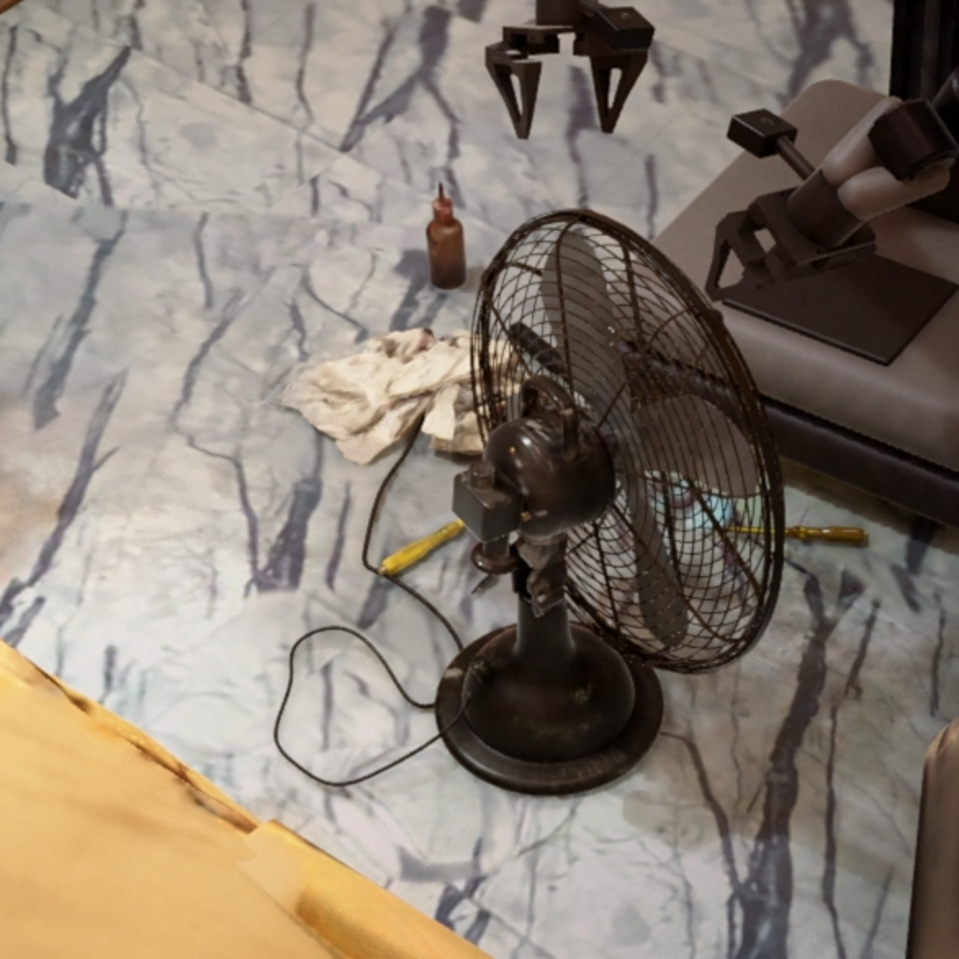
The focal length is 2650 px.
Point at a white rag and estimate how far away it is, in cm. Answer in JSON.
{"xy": [380, 390], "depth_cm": 306.9}
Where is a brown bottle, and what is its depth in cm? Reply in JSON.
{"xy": [442, 261], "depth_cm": 319.3}
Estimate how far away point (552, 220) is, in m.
2.48
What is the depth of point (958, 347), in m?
2.74
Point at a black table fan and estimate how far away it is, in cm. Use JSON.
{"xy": [524, 676], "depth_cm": 264.8}
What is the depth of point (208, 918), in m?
1.78
